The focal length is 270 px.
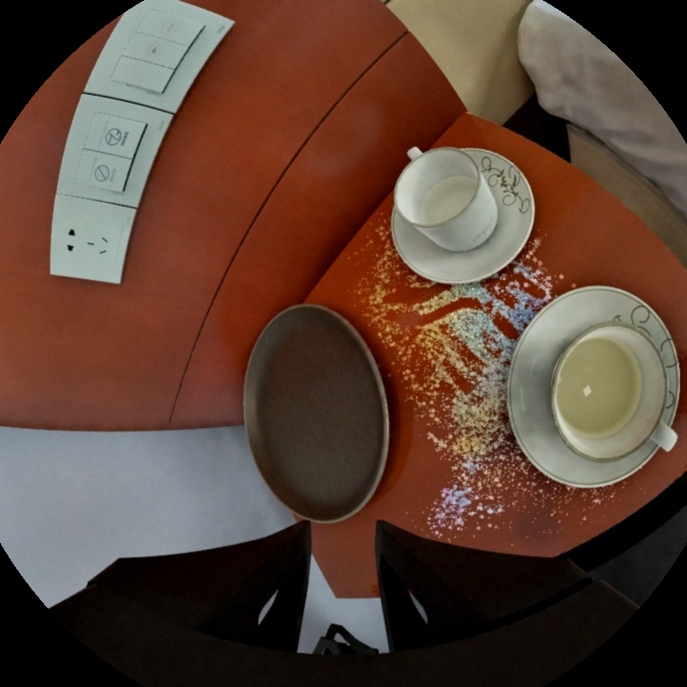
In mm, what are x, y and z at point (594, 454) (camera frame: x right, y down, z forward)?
(131, 58, 91)

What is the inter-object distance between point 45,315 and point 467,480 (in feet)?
1.547

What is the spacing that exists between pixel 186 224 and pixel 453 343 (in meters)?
0.270

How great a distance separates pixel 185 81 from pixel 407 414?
0.340 metres

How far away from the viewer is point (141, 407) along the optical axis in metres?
0.390

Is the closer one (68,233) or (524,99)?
(68,233)

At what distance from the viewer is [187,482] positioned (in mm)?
445

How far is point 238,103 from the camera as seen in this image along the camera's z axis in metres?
0.149

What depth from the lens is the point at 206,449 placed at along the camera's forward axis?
52.4cm

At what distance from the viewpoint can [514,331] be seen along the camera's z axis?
18.4 cm

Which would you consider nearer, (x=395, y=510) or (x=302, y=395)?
(x=395, y=510)

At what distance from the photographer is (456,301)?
22.1cm

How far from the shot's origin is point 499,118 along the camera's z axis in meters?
0.295

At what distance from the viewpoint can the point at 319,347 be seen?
329mm

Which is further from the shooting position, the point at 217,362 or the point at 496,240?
the point at 217,362

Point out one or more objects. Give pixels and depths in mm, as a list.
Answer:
- dark brown tray [292, 401]: 359 mm
- white cup [590, 396]: 118 mm

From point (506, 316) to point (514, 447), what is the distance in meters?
0.104

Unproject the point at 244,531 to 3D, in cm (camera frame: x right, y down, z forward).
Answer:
(-20.4, 38.8, 44.6)
